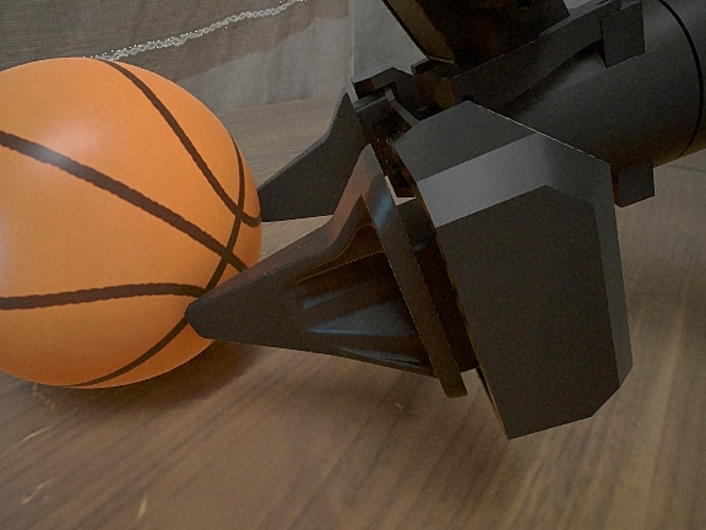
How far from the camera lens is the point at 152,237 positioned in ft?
0.364

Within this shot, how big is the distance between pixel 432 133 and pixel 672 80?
83 mm

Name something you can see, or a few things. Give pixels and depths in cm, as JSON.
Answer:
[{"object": "orange basketball", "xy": [54, 238], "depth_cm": 9.9}]

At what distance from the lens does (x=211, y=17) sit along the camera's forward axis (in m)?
0.630

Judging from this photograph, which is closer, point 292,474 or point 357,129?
point 292,474

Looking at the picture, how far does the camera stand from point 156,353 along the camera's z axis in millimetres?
128

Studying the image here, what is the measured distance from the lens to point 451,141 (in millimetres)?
73

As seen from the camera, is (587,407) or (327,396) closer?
(587,407)

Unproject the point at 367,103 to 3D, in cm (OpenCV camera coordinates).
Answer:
(0.6, -7.4, 19.4)

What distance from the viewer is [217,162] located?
131 millimetres

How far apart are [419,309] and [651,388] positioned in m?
0.155

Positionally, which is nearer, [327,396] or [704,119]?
[704,119]

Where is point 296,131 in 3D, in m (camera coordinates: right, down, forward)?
(-0.079, -0.182, 0.568)

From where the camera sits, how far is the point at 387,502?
0.432 ft

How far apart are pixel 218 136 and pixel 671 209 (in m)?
0.397

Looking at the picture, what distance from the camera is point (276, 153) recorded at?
1.537 ft

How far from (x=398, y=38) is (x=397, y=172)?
0.768 meters

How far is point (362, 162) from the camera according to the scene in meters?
0.093
